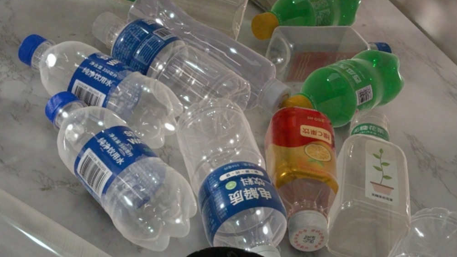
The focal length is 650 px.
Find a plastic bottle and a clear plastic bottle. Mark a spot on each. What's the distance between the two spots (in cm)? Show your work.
Plastic bottle: at (312, 172), depth ≈ 52.3 cm
Clear plastic bottle: at (149, 190), depth ≈ 45.0 cm
Gap across the image ≈ 12.4 cm
Depth gap = 52.3 - 45.0 = 7.3 cm
Distance = sqrt(gap across the image^2 + depth gap^2) = sqrt(12.4^2 + 7.3^2) = 14.4 cm
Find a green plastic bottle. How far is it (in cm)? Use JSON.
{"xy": [384, 84], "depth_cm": 67.0}
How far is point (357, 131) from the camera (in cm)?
60.0
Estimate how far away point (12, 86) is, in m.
0.593
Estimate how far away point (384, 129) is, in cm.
60.3
